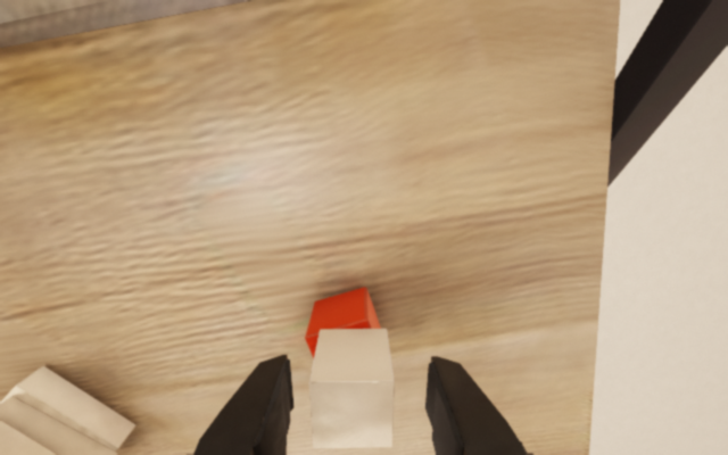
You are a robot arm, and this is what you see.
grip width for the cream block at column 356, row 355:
2.9 centimetres
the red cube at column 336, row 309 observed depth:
14.5 centimetres
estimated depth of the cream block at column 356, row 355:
11.4 centimetres
